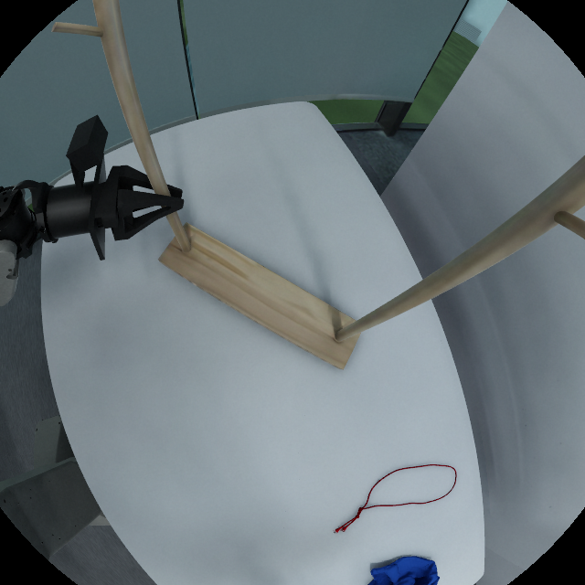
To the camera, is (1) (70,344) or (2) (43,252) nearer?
(1) (70,344)

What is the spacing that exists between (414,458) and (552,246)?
58.9 centimetres

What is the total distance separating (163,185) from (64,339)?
1.241 ft

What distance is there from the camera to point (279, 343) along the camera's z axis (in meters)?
0.38

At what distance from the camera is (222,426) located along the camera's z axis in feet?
1.10

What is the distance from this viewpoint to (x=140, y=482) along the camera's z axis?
28.6 cm

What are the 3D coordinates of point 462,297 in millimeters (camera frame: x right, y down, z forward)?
(606, 18, 747)

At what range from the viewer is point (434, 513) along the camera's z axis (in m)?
0.32

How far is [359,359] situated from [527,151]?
63.6cm

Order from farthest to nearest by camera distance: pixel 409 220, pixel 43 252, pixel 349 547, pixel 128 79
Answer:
pixel 409 220
pixel 43 252
pixel 349 547
pixel 128 79

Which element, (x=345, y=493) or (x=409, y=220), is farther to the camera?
(x=409, y=220)

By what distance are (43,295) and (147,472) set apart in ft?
1.35

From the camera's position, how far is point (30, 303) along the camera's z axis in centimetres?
95.3

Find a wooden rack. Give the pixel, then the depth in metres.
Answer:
(323, 336), 0.368 metres

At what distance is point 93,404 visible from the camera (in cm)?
31.0

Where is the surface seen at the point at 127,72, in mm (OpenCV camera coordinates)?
(-109, -145, 92)

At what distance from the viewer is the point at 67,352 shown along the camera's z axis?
12.76 inches

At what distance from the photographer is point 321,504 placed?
314 millimetres
